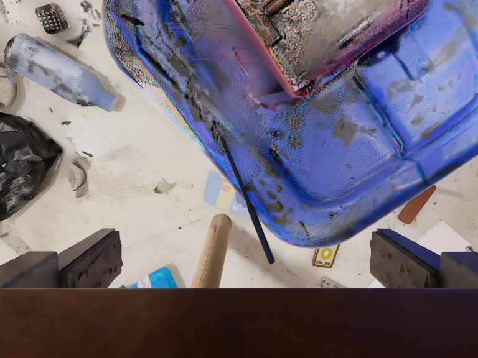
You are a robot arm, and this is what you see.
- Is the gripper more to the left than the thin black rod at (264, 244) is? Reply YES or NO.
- YES.
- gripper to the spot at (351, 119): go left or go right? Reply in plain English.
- Compared with the jaws, the spot at (351, 119) is off to the right.
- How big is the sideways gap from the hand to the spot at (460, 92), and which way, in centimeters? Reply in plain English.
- The arm's lateral step to align the jaws with the spot at (460, 92) is 14.1 cm to the right.
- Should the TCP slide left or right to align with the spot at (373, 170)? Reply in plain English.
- With the gripper as reference, the spot at (373, 170) sits to the right.
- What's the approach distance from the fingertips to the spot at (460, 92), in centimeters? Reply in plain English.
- The approach-axis offset between the TCP and the spot at (460, 92) is 12.0 cm.
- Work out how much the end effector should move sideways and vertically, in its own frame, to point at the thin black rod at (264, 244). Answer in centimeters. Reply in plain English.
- To center the thin black rod at (264, 244) on the tool axis, the gripper moves 1.7 cm to the right and 4.0 cm down.
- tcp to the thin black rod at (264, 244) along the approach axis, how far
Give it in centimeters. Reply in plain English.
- The fingertips would come level with the thin black rod at (264, 244) after a forward move of 13.9 cm.
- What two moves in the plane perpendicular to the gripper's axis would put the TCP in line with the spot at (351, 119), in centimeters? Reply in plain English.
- The sideways and vertical offset from the gripper's axis to the spot at (351, 119) is 7.3 cm to the right and 5.0 cm up.
